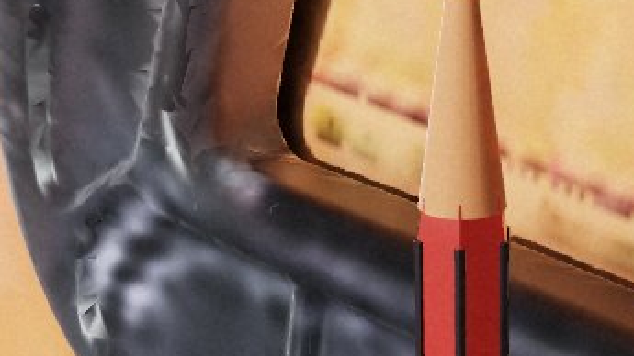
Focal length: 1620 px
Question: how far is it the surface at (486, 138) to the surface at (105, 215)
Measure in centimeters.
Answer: Approx. 12 centimeters.

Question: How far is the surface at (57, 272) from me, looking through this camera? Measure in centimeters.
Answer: Approx. 23 centimeters.

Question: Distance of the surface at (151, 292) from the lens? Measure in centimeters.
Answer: Approx. 22 centimeters.

